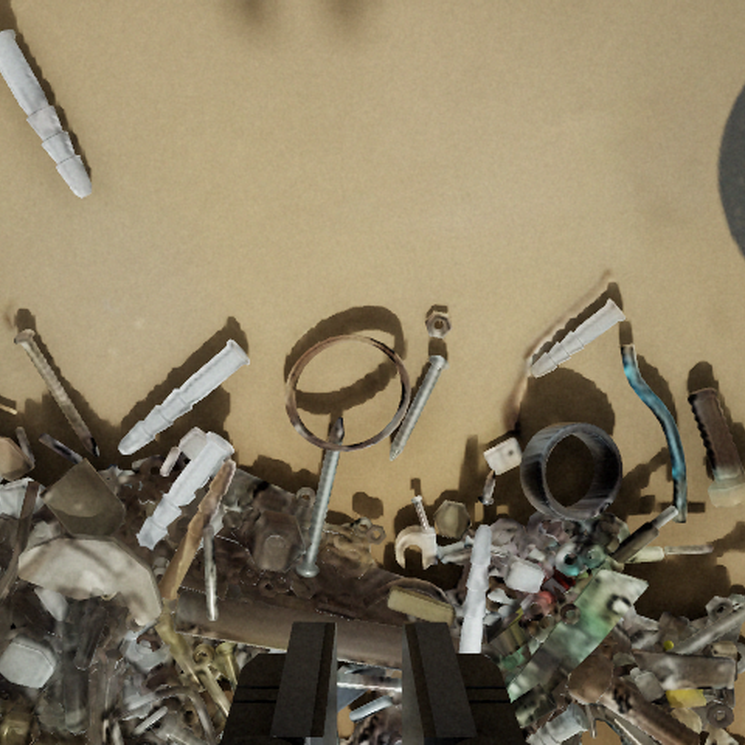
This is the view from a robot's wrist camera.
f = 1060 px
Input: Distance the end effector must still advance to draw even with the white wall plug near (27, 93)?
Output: 10.0 cm
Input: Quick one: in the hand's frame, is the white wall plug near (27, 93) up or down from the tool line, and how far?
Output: Up: 9.6 cm
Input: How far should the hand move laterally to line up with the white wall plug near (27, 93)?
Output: Left: 7.7 cm
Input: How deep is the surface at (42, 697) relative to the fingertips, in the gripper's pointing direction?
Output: 9.6 cm
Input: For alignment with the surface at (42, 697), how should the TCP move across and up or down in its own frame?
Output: Left: 8.0 cm, down: 5.0 cm
